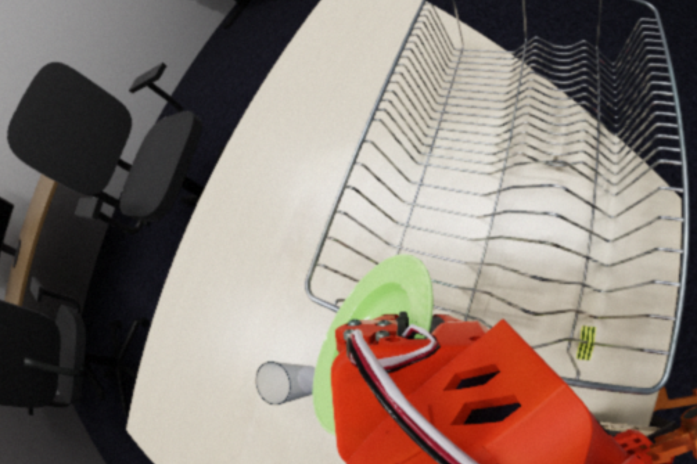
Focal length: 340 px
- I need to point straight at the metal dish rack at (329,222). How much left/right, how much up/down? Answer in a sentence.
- Centering the claw on the metal dish rack at (329,222) means moving it 2.4 inches to the left and 2.0 inches up.
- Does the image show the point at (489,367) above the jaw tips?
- No.
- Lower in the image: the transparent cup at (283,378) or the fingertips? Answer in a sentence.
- In the image, the transparent cup at (283,378) appears lower than the fingertips.
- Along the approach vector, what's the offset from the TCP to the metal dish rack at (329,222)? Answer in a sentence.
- The forward distance from the fingertips along the approach axis to the metal dish rack at (329,222) is 4.4 inches.
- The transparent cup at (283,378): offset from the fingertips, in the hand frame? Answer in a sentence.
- Your fingertips get to the transparent cup at (283,378) if you move the hand 5.0 inches to the left, 5.0 inches down and 5.6 inches forward.
